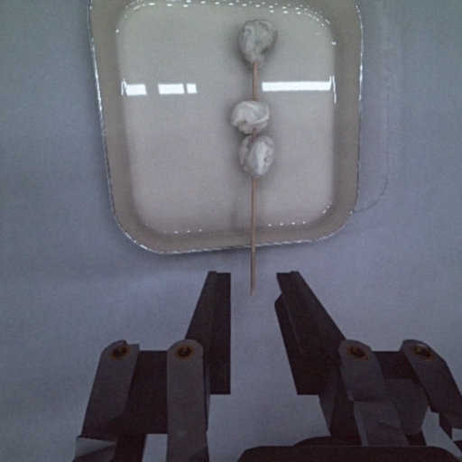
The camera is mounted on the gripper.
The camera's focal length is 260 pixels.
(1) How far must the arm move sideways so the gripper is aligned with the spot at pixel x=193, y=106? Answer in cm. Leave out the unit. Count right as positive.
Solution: -3.5
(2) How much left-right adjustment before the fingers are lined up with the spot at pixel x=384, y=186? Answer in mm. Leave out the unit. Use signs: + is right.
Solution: 101
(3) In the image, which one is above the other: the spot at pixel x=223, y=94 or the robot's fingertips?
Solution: the spot at pixel x=223, y=94
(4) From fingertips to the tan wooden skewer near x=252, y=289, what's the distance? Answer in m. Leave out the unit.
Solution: 0.019
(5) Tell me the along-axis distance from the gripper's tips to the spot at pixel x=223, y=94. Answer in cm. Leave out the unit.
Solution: 5.4
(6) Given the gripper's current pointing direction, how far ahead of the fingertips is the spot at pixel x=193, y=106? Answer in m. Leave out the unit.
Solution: 0.050
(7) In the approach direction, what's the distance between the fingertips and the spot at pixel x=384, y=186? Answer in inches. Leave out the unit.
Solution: 2.7
